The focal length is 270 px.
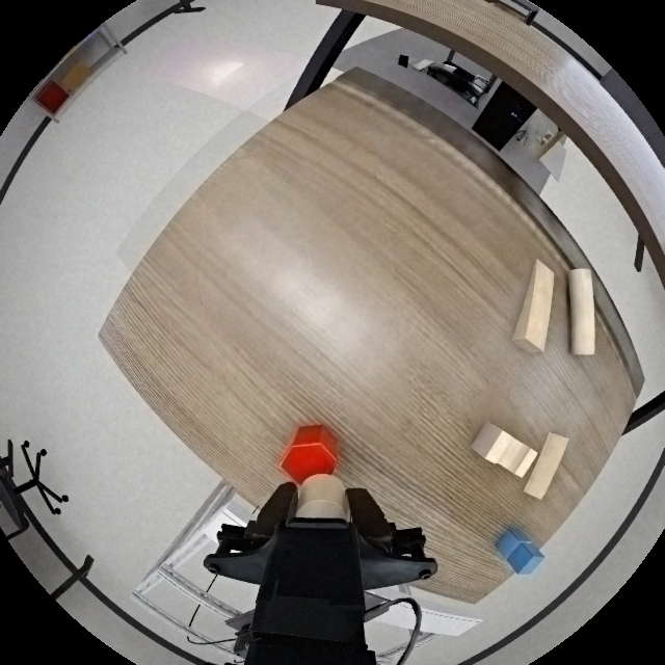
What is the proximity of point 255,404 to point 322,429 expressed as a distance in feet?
0.20

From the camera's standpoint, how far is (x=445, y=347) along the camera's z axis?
21.3 centimetres

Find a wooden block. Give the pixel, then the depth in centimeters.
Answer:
(528, 327), 19.4 centimeters

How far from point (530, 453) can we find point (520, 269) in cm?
17.8

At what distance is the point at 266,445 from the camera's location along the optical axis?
214mm

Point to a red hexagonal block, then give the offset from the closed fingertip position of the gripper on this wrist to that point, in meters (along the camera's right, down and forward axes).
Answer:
[309, 446], offset (-0.010, -0.023, 0.032)

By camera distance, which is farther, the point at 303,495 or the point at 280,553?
the point at 303,495

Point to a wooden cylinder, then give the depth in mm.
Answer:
[580, 317], 190 mm

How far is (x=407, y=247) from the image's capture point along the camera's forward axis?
0.21m

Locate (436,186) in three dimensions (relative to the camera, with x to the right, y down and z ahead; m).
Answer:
(0.100, -0.140, 0.214)

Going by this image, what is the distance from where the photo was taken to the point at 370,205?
215mm

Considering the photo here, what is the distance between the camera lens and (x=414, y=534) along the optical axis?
10.1 cm

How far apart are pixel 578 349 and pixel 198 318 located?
37.6 cm

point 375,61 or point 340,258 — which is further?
point 375,61

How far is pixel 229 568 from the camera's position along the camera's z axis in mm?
76

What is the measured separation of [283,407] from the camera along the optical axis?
214mm

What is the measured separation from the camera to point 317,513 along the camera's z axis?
0.12 metres

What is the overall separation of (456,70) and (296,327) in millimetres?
1829

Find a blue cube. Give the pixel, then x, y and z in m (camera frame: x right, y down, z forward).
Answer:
(526, 557), at (0.212, 0.246, 0.159)

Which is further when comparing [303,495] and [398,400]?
[398,400]

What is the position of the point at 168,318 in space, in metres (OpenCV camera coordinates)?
(-0.153, -0.013, 0.216)
